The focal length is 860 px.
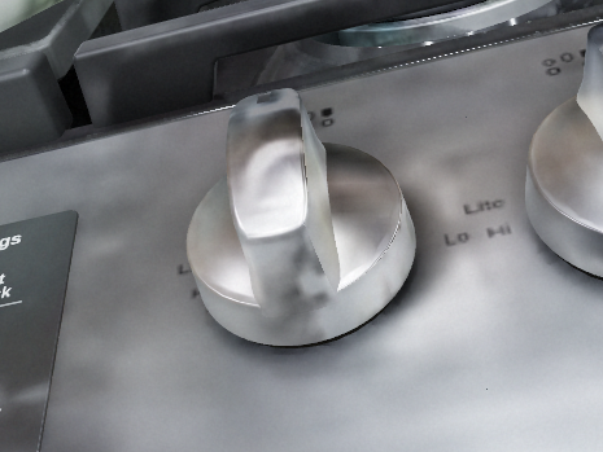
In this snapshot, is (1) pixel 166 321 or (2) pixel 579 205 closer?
(2) pixel 579 205

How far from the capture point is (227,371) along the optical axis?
187mm

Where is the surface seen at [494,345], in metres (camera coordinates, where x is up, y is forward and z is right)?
(-0.024, 0.175, 0.039)

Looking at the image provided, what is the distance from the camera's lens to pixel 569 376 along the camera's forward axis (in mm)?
166

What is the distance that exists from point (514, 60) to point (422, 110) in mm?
30

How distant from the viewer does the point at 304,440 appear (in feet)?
0.560

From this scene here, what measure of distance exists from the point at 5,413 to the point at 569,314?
124mm

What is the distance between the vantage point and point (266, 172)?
6.63 inches

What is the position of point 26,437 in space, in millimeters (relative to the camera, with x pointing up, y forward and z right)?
(-46, 186, -59)

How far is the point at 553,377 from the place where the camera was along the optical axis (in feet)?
0.547

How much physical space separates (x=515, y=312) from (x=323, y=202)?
46 mm

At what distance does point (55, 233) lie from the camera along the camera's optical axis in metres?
0.229

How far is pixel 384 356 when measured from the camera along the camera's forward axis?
0.588 ft

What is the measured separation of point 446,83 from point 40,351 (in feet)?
0.411

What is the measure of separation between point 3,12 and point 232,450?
0.615 feet

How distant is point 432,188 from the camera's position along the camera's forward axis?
0.208m

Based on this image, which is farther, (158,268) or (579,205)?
(158,268)

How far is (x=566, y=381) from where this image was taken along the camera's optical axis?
6.51 inches

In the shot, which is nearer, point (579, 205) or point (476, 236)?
point (579, 205)

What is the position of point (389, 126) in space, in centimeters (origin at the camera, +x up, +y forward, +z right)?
(2.6, 22.7, 2.3)

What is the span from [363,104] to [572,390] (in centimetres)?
10.3
